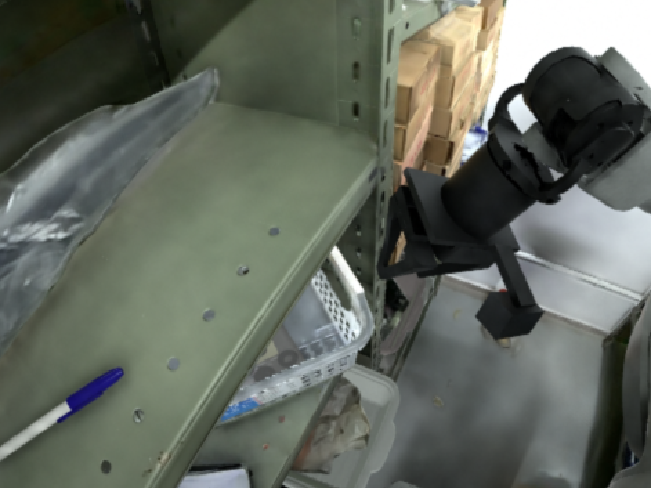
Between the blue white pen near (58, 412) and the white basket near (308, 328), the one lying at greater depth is the white basket.
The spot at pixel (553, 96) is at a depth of 7.3 in.
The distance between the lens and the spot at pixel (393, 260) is 21.9 in.
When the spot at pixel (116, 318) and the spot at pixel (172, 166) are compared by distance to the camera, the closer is the spot at pixel (116, 318).
